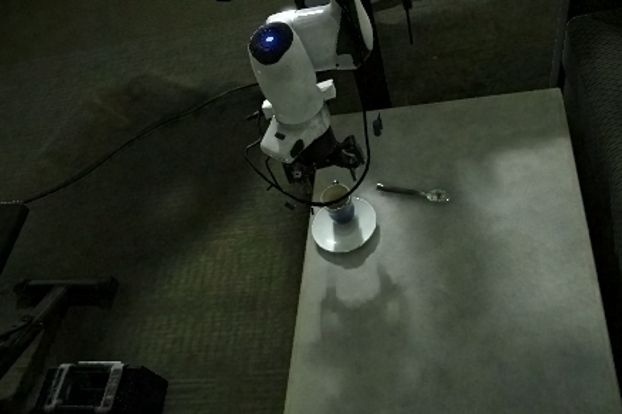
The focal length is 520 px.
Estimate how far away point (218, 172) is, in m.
1.923
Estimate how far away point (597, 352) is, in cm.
86.1
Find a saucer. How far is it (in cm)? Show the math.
Position in the image: (356, 238)
Edge pixels: (313, 237), (375, 216)
Span in pixels = √((375 − 313)² + (237 − 216)²) = 65 px
Actual span ≈ 13.8 cm
Depth = focal length × actual span ÷ span in pixels = 520 × 13.8 ÷ 65 = 110.4 cm
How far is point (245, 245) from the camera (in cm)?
171.8
